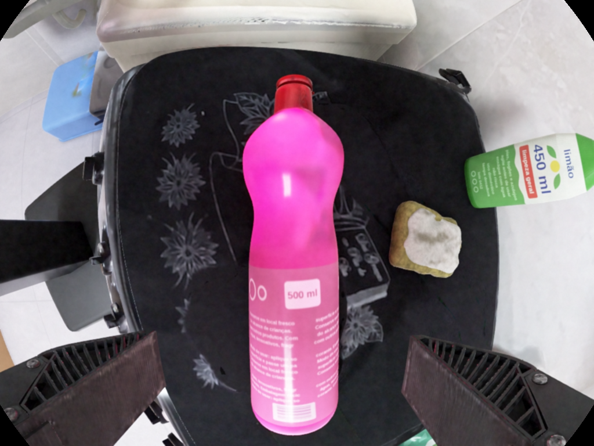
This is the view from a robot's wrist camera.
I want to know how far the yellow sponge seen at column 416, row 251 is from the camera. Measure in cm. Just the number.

20.1

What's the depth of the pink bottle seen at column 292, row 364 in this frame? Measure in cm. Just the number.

12.8

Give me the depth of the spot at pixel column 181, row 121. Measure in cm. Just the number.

17.4

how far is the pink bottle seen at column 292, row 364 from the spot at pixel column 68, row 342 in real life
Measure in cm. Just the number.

150.1

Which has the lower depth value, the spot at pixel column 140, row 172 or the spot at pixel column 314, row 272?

spot at pixel column 314, row 272

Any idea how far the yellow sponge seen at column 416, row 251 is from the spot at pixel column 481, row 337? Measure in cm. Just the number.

25.3

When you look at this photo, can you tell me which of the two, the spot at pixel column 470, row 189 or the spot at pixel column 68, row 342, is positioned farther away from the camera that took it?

spot at pixel column 68, row 342

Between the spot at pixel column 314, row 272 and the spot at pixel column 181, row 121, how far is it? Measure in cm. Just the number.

16.1

